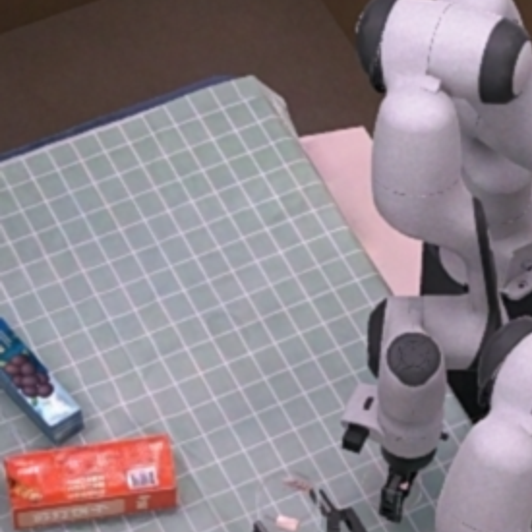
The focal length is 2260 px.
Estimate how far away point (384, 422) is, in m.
2.909
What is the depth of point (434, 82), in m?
2.696
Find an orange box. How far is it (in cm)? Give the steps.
Location: (113, 474)
Opposite edges: (10, 493), (173, 469)
Size in pixels = sqrt((173 - 10)^2 + (493 - 469)^2) = 165 px
True size: about 21.8 cm
Distance = focal length * true size / size in pixels = 2260 * 21.8 / 165 = 298.6 cm
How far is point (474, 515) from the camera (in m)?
2.532
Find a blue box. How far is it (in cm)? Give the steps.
Location: (31, 380)
Opposite edges: (11, 400), (46, 369)
Size in pixels = sqrt((46 - 11)^2 + (400 - 369)^2) = 47 px
True size: about 6.7 cm
Distance = focal length * true size / size in pixels = 2260 * 6.7 / 47 = 322.2 cm
